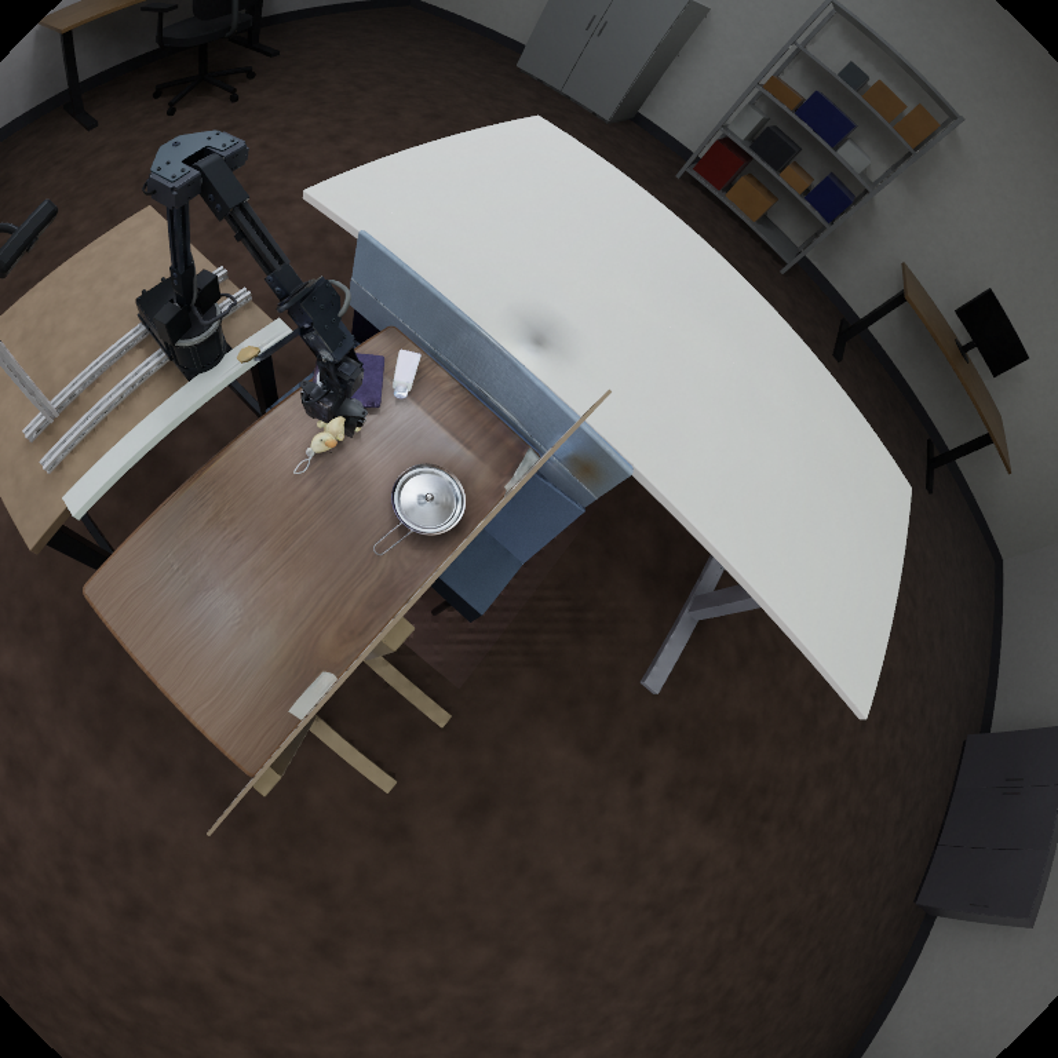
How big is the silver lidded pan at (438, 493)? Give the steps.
Real span ≈ 9.8 cm
Opposite edges: (393, 500), (461, 500)
Span in pixels = 461 − 393 = 68 px
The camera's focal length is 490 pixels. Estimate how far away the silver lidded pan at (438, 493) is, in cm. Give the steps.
Distance = focal length × real span ÷ span in pixels = 490 × 9.8 ÷ 68 = 70.6 cm
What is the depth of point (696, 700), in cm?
156.4
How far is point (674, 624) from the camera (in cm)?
160.1
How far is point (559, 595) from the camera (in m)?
1.487
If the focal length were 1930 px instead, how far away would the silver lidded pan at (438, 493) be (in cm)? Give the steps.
Distance = focal length × real span ÷ span in pixels = 1930 × 9.8 ÷ 68 = 278.1 cm
